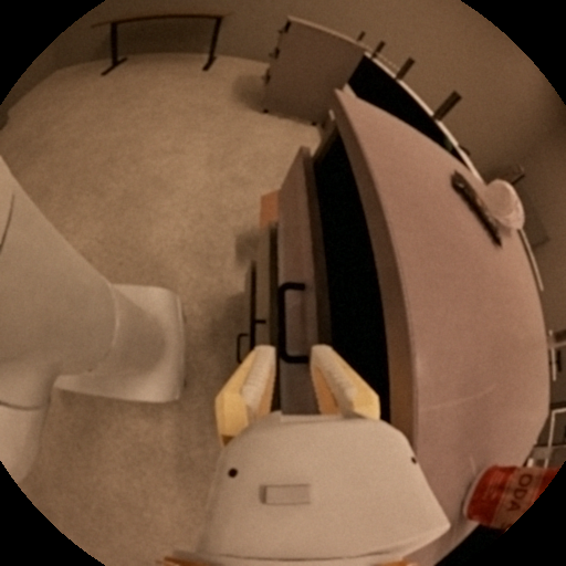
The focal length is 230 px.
The z-distance from the camera to the black snack bar at [468, 196] is 23.1 centimetres.
The distance of the black snack bar at [468, 196] from the white plastic bottle at [503, 195] is about 10.9 centimetres.
The white plastic bottle at [503, 195] is at a depth of 23.4 centimetres.
Pixel [383, 211] and pixel [322, 441] differ in depth, and the closer of them is pixel [322, 441].
The distance from the camera to pixel [360, 150] comes out to 18.4 centimetres.
By my estimate, pixel [264, 364] is 14.5 centimetres from the camera.
The estimated depth of pixel [481, 265] from the camera is 19.4 centimetres.
In this image, the depth of pixel [392, 98] is roughly 105.1 centimetres.
